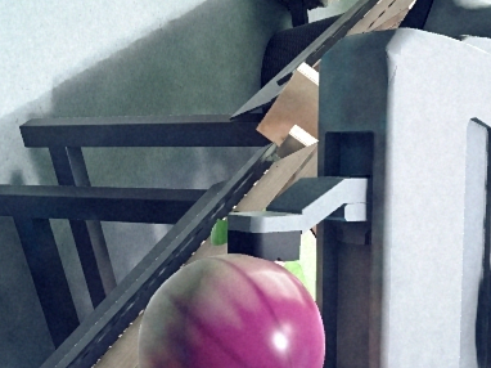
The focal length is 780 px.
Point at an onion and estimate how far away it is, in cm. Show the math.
Position in the image: (201, 364)
Edge pixels: (138, 337), (325, 337)
Span in pixels = 325 - 138 = 187 px
Actual span: about 5.4 cm
Depth = focal length * actual span / span in pixels = 780 * 5.4 / 187 = 22.5 cm
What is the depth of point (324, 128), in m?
0.274
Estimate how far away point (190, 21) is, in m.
1.416
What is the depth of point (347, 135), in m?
0.275
